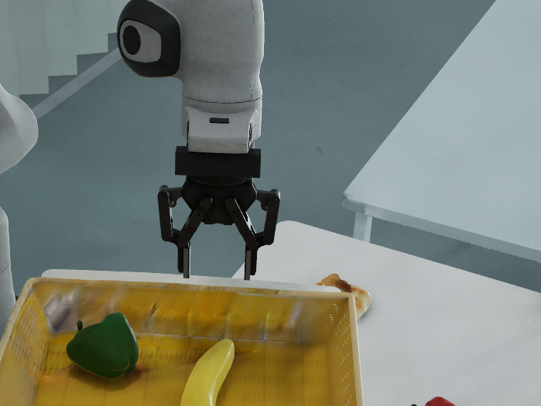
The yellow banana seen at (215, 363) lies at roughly 1.50 meters from the camera.
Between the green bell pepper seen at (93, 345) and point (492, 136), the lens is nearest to the green bell pepper seen at (93, 345).
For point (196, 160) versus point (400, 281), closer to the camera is point (196, 160).
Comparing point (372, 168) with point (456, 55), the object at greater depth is point (456, 55).
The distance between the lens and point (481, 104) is 2.91 meters.
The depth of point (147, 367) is 1.55 meters.
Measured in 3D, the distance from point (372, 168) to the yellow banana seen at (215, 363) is 1.20 meters.
